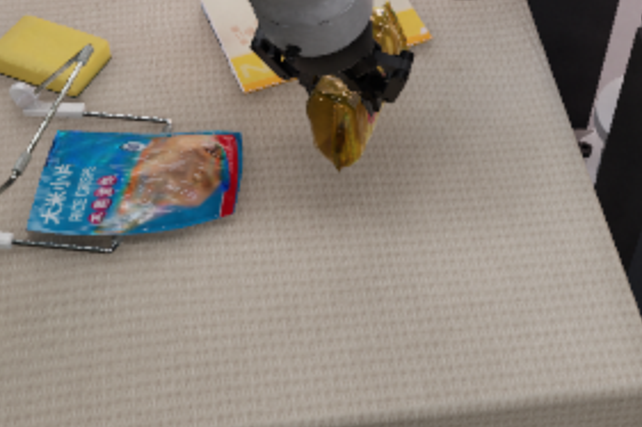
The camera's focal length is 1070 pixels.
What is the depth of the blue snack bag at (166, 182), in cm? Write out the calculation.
Physical span ≈ 18.2 cm
Edges: (38, 182), (239, 182)
Span in the image = 239 - 38 = 201 px
Distance from the camera = focal length × physical span / span in the image = 1070 × 18.2 / 201 = 96.9 cm
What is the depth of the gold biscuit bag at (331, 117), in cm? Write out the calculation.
Physical span ≈ 6.4 cm
Edges: (308, 100), (365, 144)
Span in the image = √((365 - 308)² + (144 - 100)²) = 72 px
Distance from the camera = focal length × physical span / span in the image = 1070 × 6.4 / 72 = 95.1 cm
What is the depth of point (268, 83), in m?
1.095
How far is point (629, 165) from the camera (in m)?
1.225
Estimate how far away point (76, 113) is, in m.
1.061
